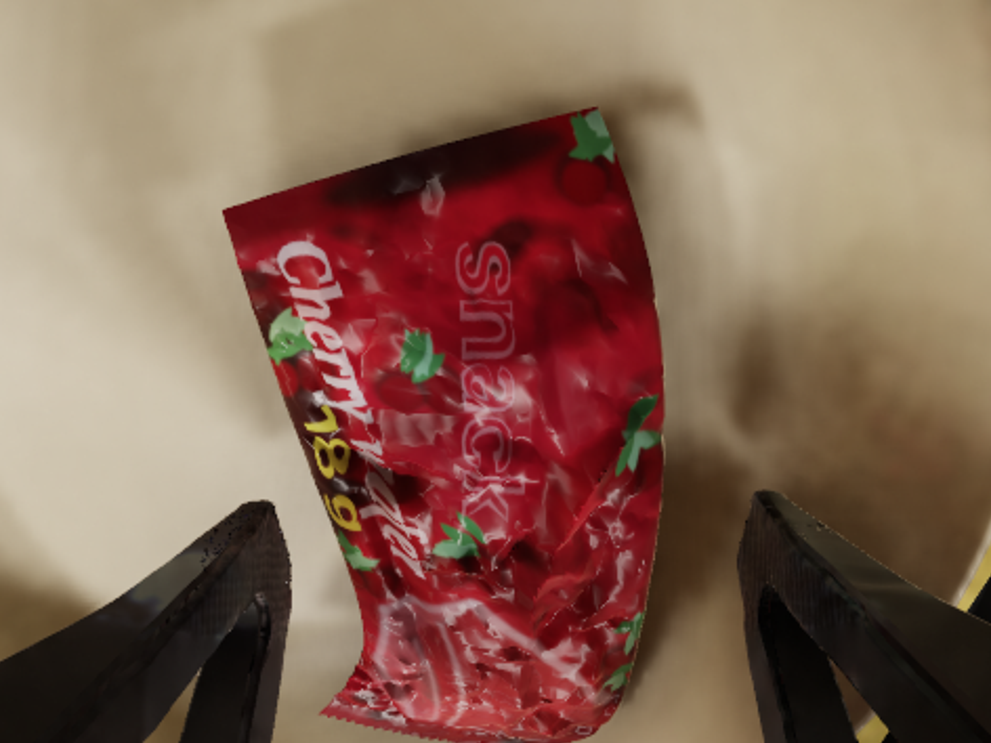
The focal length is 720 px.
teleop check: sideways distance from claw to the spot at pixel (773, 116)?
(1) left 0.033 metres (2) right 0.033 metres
2
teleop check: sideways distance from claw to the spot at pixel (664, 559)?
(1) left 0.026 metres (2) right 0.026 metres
2
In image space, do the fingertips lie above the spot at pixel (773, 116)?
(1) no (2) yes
1
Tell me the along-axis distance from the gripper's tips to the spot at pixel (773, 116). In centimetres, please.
1.4 centimetres
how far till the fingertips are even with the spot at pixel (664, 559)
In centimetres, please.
1.3 centimetres
